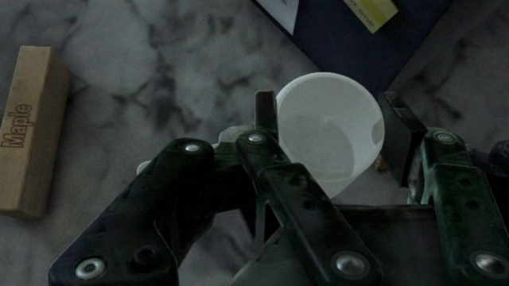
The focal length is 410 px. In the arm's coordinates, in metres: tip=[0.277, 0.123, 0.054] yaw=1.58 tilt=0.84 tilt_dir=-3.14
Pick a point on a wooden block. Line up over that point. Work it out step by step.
Wooden block: pixel (46, 96)
Spot straight below the gripper: (306, 140)
Gap right in the picture ≈ -0.121 m
Gap up in the picture ≈ 0.013 m
Picture right, in the arm's axes = (cos(yaw), sin(yaw)) = (cos(1.58), sin(1.58)) = (-0.009, 1.000)
Picture up, in the arm's axes = (-sin(yaw), cos(yaw)) = (-1.000, -0.009)
Move = gap right · picture right + gap up · picture up = -0.121 · (-0.009, 1.000) + 0.013 · (-1.000, -0.009) = (-0.012, -0.121) m
New position = tip + move = (0.277, 0.123) + (-0.012, -0.121) = (0.265, 0.002) m
Length of the move = √((-0.012)² + (-0.121)²) = 0.122 m
Lined up already (within 0.02 m)? 0.122 ≥ 0.02, so no
